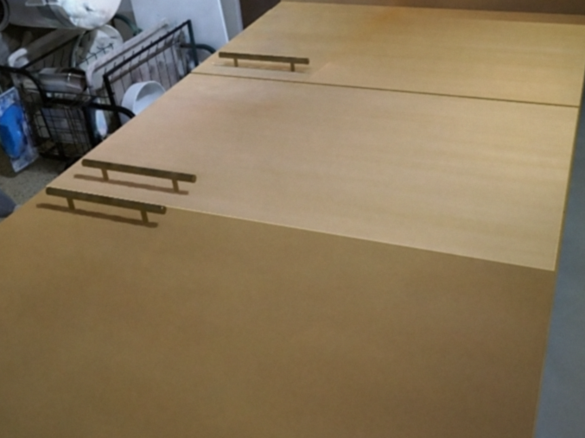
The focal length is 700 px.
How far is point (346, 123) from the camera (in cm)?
120.8
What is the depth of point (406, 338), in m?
0.761
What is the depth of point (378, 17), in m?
1.663
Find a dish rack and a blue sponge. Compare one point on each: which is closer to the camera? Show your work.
Dish rack: at (156, 52), depth ≈ 190.8 cm
Blue sponge: at (15, 136), depth ≈ 170.5 cm
Compare the depths: 170.5 < 190.8
Closer: blue sponge
